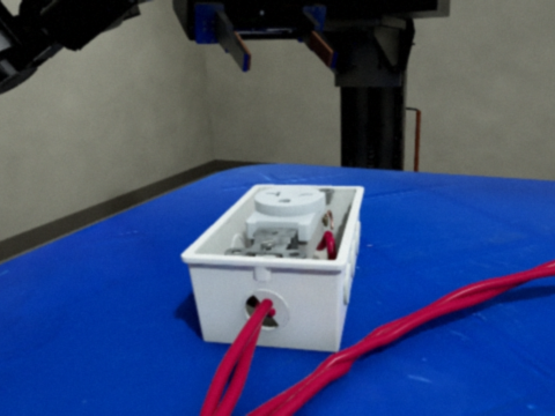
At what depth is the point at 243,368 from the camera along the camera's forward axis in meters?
0.17

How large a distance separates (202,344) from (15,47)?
25.27 inches

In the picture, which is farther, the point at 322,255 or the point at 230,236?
the point at 322,255

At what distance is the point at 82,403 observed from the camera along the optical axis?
18.1 cm

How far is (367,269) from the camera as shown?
0.895 ft

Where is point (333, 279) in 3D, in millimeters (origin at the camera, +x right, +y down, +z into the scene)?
(22, 28, 184)

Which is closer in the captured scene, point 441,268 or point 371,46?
point 441,268

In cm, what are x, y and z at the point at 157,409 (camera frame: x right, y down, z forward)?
(-4.4, 7.4, 17.4)

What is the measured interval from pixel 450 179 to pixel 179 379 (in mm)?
349

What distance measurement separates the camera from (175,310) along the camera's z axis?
0.24 meters

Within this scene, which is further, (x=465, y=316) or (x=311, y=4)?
(x=311, y=4)

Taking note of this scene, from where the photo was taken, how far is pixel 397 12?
69.2 cm

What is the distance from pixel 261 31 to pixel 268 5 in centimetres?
2.8

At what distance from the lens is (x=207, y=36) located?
17.91 inches

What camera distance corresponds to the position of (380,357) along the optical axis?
0.636 ft

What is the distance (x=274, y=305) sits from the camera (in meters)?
0.20

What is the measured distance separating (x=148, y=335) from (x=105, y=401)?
0.04 m
